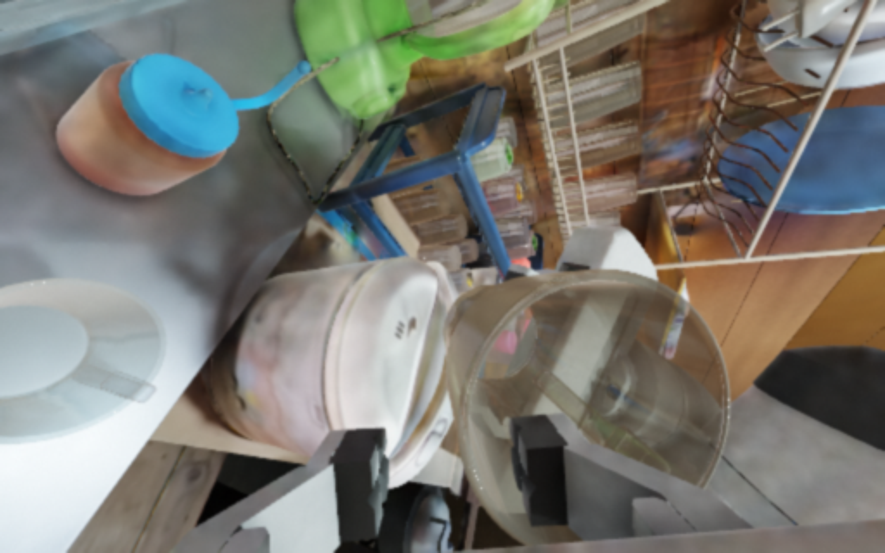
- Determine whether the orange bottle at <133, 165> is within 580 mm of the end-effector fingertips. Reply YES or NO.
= YES.
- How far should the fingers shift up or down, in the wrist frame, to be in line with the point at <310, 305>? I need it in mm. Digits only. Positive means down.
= -13
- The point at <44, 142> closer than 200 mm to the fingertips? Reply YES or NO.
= NO.
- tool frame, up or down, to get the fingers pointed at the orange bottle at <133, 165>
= up
